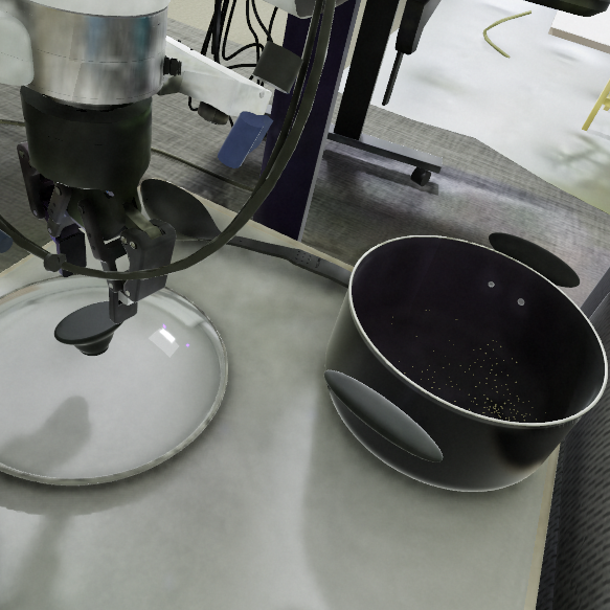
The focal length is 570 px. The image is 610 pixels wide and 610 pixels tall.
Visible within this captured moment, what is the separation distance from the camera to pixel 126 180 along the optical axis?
1.166 feet

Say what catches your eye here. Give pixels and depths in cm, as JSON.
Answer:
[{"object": "black pot", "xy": [412, 362], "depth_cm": 58.9}]

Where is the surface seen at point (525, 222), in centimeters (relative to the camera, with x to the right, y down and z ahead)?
(68.2, -25.6, 178.4)

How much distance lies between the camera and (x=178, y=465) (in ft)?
1.49

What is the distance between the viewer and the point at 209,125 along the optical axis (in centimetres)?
183.2

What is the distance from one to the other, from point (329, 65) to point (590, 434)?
57.6cm

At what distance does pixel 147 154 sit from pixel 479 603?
0.39 m

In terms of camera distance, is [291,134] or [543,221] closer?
[291,134]

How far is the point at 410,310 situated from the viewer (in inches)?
24.89

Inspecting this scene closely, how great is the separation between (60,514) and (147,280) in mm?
181

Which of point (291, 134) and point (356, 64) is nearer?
point (291, 134)

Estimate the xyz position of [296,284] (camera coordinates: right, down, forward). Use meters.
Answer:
(-0.010, -0.024, 0.647)

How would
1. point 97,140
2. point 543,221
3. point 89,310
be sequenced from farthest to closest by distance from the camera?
point 543,221
point 89,310
point 97,140

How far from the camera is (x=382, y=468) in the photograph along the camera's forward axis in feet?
1.61

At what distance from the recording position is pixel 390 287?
601 mm

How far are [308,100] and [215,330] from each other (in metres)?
0.33

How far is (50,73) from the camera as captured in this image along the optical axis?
29.4 cm

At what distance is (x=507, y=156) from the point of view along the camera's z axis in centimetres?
212.3
